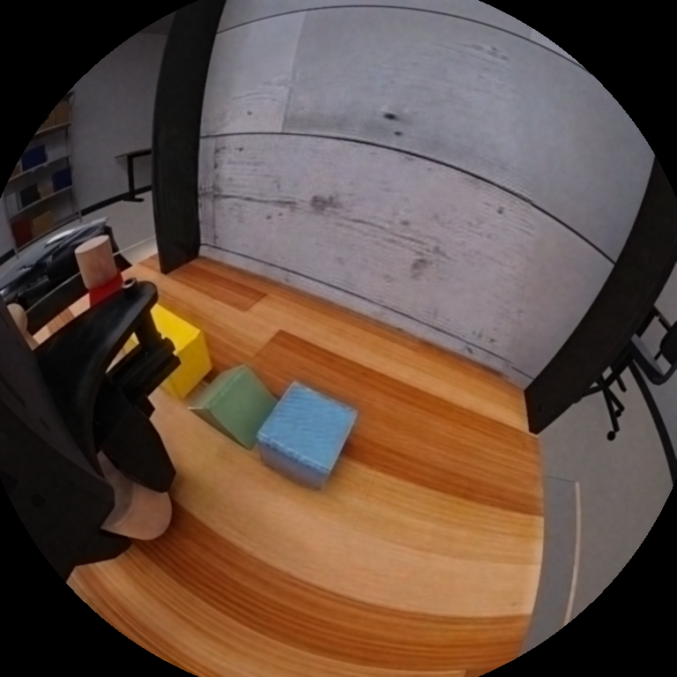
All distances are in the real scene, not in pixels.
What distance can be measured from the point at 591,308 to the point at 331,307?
0.631 ft

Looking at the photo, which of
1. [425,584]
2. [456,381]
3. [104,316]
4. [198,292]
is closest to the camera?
[104,316]

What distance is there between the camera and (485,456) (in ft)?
0.385

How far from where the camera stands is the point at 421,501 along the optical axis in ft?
0.317

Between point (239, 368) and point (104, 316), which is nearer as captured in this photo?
point (104, 316)

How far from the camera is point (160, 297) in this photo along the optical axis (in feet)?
0.551

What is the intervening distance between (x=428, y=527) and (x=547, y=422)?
11.0 centimetres

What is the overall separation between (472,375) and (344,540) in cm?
14.1

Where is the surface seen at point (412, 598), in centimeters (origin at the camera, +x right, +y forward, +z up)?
(3.0, 6.0, -10.7)

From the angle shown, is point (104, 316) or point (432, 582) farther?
point (432, 582)

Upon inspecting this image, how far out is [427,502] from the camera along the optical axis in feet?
0.316

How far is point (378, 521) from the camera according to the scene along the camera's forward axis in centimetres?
8.8

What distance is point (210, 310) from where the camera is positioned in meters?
0.167

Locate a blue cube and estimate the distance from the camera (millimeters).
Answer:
(304, 450), 81 millimeters

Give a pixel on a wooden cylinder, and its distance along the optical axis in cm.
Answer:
(101,260), 11.3 cm

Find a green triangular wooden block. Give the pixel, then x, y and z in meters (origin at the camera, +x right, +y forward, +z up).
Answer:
(226, 407), at (-0.049, 0.099, -0.030)

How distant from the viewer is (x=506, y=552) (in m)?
0.074

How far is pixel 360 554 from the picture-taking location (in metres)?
0.076

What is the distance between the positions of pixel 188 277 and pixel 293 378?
14.5 cm

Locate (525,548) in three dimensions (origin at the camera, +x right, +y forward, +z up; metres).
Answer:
(0.100, 0.073, -0.112)
